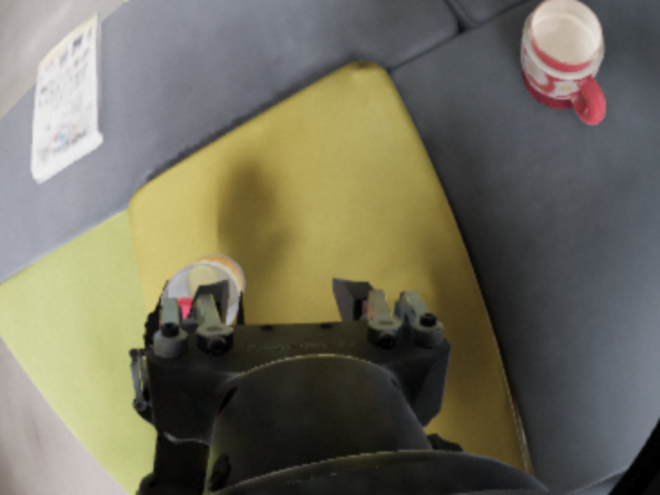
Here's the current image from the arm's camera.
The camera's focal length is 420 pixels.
Any idea how far the white illustrated book at 67,78 is from the point at 181,481? Answer: 84.5 centimetres.
The point at 436,353: less than 20 centimetres from camera? Answer: Yep.
how far away is the point at 594,69 from the camera in this shot Answer: 34.3 centimetres.
I want to know how far the white illustrated book at 67,78 is from the camera. Answer: 74.1 centimetres.
